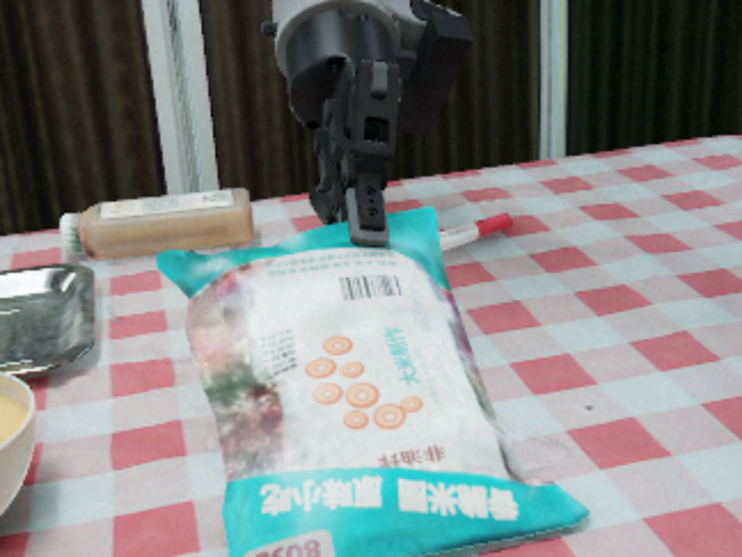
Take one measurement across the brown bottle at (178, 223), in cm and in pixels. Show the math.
Physical size ≈ 14.2 cm
Opposite edges: (80, 234), (252, 215)
Size in the image = sqrt((252 - 80)^2 + (234 - 215)^2) = 173 px
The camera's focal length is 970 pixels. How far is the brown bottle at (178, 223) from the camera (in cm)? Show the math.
Depth = focal length * physical size / size in the image = 970 * 14.2 / 173 = 79.6 cm
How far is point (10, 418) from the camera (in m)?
0.494
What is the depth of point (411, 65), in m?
0.672
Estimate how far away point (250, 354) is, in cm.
50.7
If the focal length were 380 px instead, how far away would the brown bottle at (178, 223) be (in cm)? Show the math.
Depth = focal length * physical size / size in the image = 380 * 14.2 / 173 = 31.2 cm
